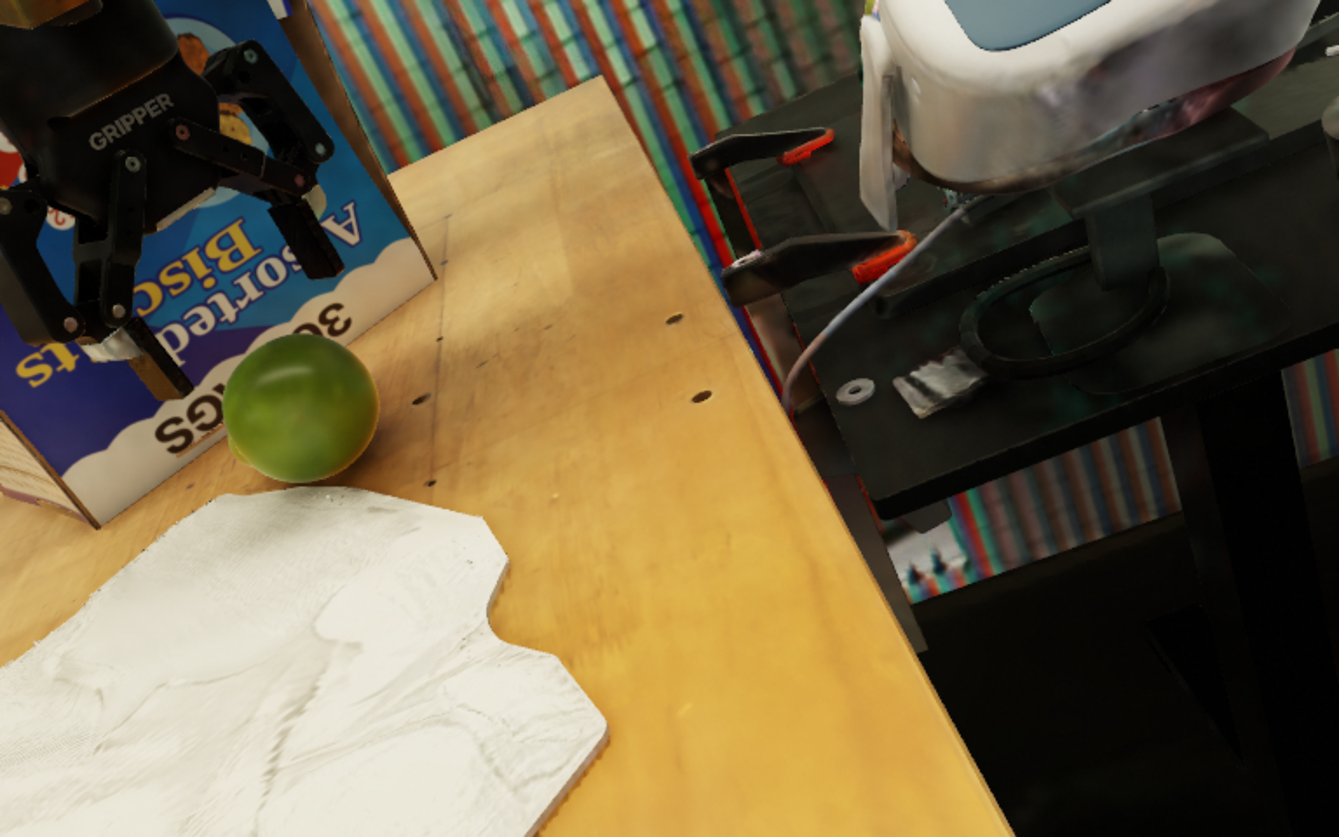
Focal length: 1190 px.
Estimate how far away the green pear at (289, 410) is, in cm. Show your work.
Physical size ≈ 6.5 cm
Edge pixels: (225, 423), (378, 392)
Size in the image = √((378 - 225)² + (423 - 392)²) = 156 px
Depth = focal length · physical size / size in the image = 1190 · 6.5 / 156 = 49.6 cm
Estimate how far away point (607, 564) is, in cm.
39.0
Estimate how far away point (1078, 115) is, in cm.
41.9
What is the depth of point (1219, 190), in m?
0.609
